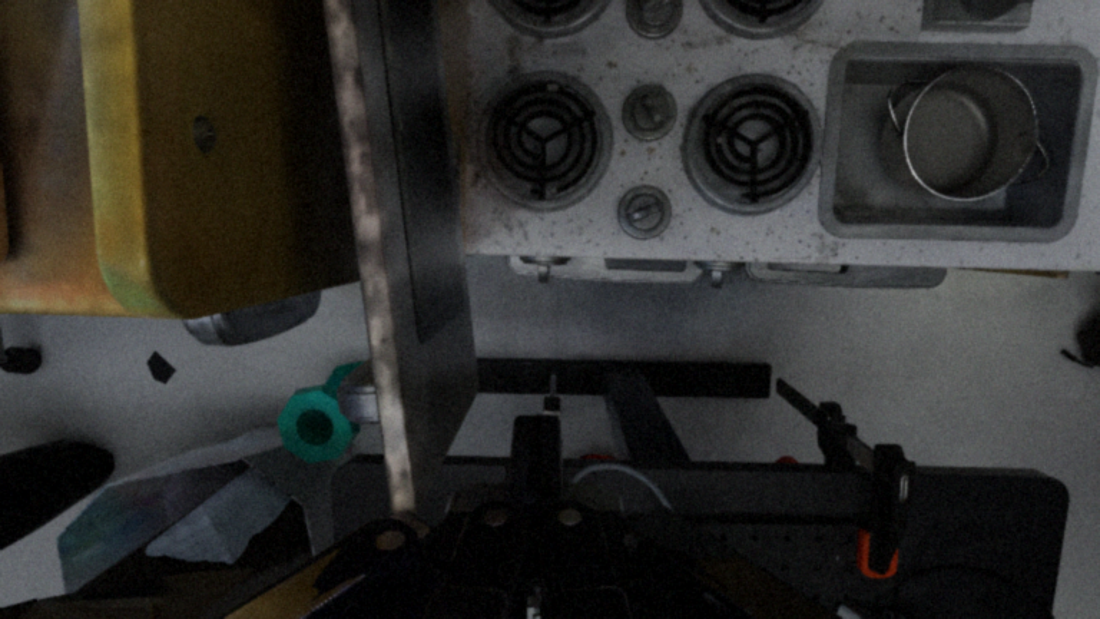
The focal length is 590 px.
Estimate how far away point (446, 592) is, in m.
0.091
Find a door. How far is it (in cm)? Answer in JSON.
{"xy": [418, 417], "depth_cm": 21.2}
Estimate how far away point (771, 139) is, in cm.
56.7
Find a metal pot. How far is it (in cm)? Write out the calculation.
Position in the image: (958, 161)
Endpoints: (945, 73), (975, 198)
Size in the image = √((975 - 945)² + (198 - 73)²) = 129 px
True size ≈ 12.8 cm
Distance from the camera = focal length × true size / size in the image = 590 × 12.8 / 129 = 58.5 cm
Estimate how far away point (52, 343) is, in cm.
120.0
